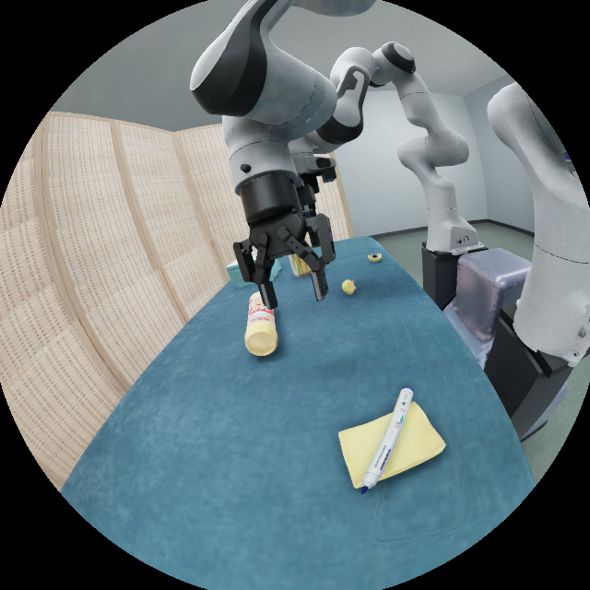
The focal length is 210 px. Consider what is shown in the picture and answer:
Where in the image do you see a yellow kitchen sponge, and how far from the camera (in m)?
(415, 442), 0.147 m

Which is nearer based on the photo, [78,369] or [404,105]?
[78,369]

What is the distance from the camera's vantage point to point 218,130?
1077mm

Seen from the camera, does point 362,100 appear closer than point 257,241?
No

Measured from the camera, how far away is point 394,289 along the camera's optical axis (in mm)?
466

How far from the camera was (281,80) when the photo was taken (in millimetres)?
126

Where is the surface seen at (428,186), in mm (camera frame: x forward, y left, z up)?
(511, -417, 339)

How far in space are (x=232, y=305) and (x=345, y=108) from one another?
0.606m

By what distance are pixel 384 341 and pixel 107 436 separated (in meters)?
0.555

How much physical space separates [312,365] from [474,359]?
25.5 cm

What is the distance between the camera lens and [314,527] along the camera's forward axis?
108mm

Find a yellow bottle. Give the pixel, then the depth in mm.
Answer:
[264, 321], 383 mm

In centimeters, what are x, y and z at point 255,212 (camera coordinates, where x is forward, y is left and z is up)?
(23.6, 4.7, 9.8)

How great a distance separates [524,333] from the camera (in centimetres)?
18.2

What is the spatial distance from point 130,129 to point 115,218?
529 mm

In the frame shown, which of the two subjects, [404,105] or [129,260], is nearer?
[404,105]

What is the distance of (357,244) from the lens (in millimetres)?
916

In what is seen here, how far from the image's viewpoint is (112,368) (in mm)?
495

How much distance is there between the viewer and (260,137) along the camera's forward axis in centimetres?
21.2
